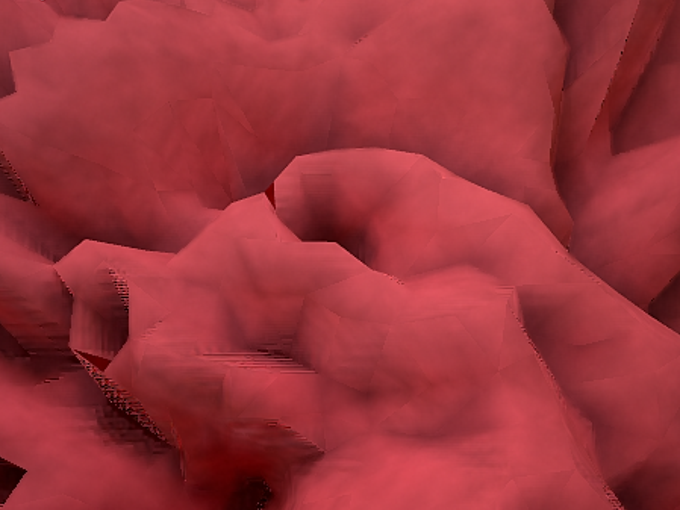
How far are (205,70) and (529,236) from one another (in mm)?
25

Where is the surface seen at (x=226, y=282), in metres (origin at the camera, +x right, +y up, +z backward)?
(-0.006, -0.001, -0.097)

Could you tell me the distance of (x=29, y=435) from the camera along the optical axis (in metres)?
0.098

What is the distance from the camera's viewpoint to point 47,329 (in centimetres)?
10.3

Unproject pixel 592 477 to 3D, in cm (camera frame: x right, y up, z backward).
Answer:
(1.2, -1.1, -8.7)

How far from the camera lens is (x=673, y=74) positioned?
11.7 cm

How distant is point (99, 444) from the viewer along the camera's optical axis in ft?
0.329

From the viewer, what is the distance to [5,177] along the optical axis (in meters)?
0.108

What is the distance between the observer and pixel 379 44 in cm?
11.1

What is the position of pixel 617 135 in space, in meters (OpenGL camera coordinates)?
(0.018, 0.008, -0.117)

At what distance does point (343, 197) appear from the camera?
102mm

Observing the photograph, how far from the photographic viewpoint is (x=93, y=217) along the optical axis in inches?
4.18

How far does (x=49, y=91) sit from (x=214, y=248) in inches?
0.59

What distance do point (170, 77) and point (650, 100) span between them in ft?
0.104

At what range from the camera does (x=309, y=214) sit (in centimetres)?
10.2

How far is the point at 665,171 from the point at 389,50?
0.018 meters
